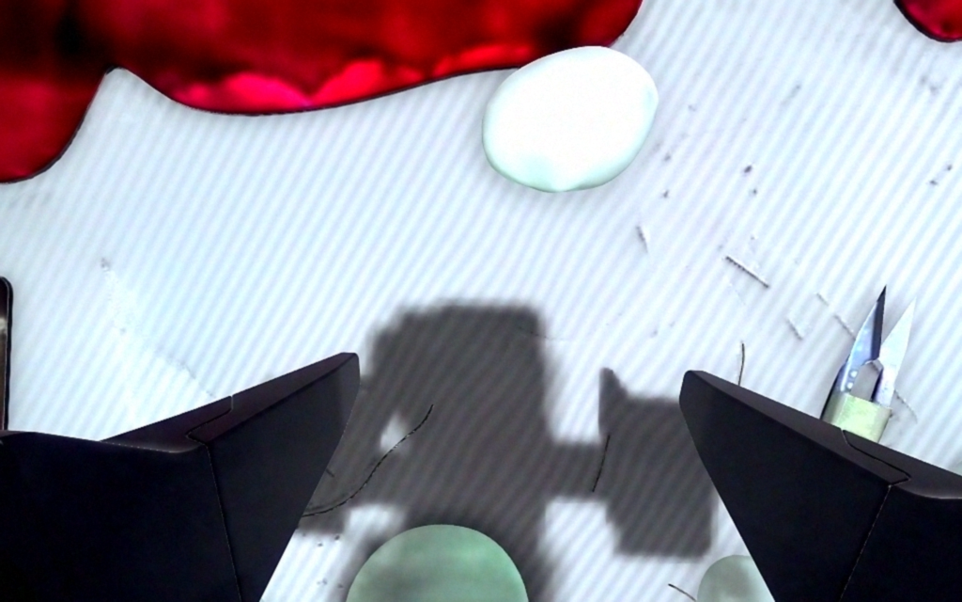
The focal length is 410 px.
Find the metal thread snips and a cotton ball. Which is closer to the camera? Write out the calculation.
Metal thread snips: pixel (858, 417), depth: about 16.9 cm
Cotton ball: pixel (566, 93), depth: about 13.7 cm
Depths: 13.7 < 16.9
Closer: cotton ball
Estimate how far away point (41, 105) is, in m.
0.167
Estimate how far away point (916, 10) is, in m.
0.164
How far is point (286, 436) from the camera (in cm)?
7.8
